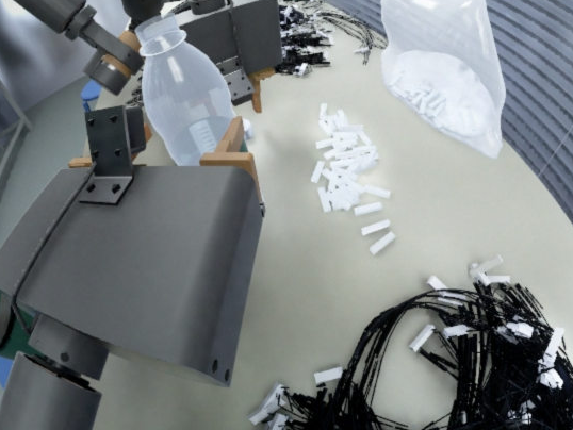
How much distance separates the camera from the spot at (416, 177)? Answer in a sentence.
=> Measured from the camera, the spot at (416, 177) is 32.4 centimeters away.
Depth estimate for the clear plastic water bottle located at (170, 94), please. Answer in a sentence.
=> The distance between the lens and the clear plastic water bottle located at (170, 94) is 15.4 centimeters.
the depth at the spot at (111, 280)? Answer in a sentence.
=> Relative to the camera, the spot at (111, 280) sits at a depth of 8.9 centimeters.
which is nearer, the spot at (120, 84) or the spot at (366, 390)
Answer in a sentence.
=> Between the spot at (120, 84) and the spot at (366, 390), the lens is nearest to the spot at (366, 390).
